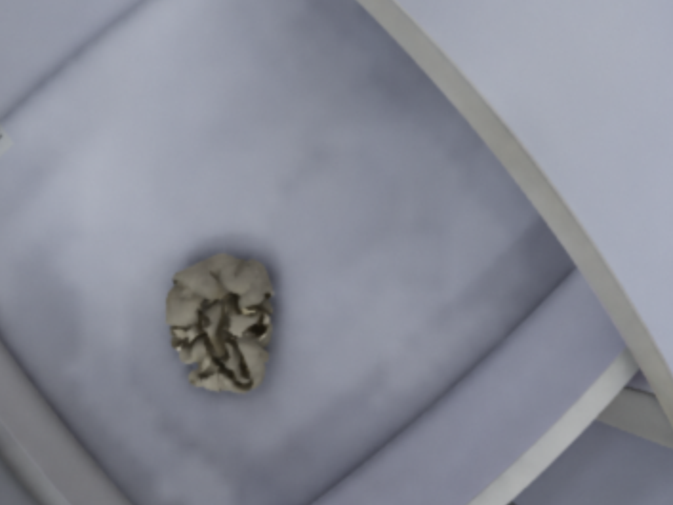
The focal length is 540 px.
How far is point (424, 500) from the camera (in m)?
0.259
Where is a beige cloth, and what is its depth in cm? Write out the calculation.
Pixel: (216, 321)
Opposite edges: (215, 390), (222, 253)
Apparent span = √((222 − 215)² + (390 − 253)²) = 137 px
Physical span ≈ 8.6 cm
Depth = focal length × physical span / apparent span = 540 × 8.6 / 137 = 33.9 cm
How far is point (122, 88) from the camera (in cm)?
36.3
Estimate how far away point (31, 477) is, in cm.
28.8
